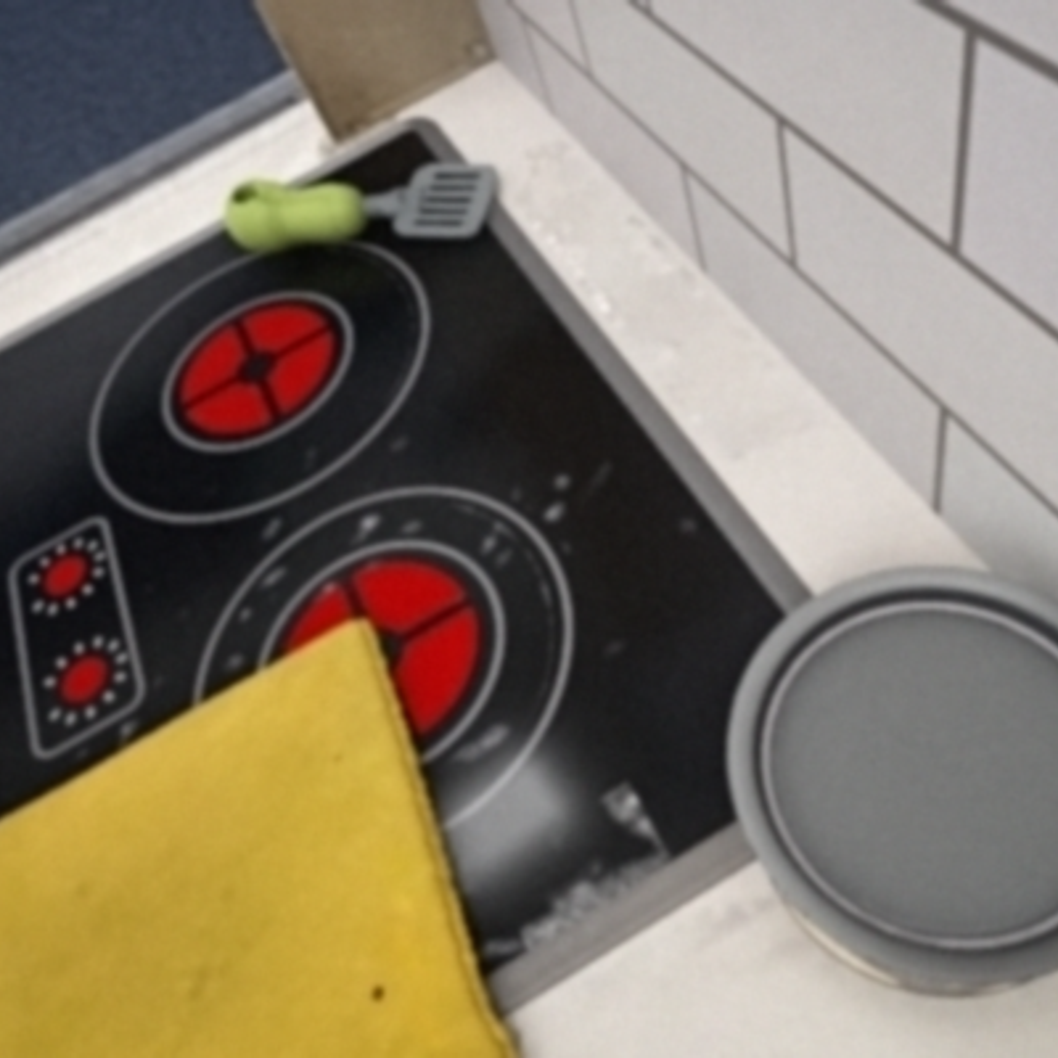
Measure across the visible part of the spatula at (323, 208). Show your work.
Actual span ≈ 8.6 cm
Opposite edges: (225, 216), (491, 197)
Apparent span = √((491 - 225)² + (216 - 197)²) = 267 px
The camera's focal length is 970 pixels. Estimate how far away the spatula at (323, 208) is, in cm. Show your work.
Depth = focal length × actual span / apparent span = 970 × 8.6 / 267 = 31.2 cm
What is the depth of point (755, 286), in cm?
24.2
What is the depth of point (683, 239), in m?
0.273
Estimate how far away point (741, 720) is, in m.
0.162
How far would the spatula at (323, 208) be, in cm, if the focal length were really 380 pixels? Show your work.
Depth = focal length × actual span / apparent span = 380 × 8.6 / 267 = 12.2 cm
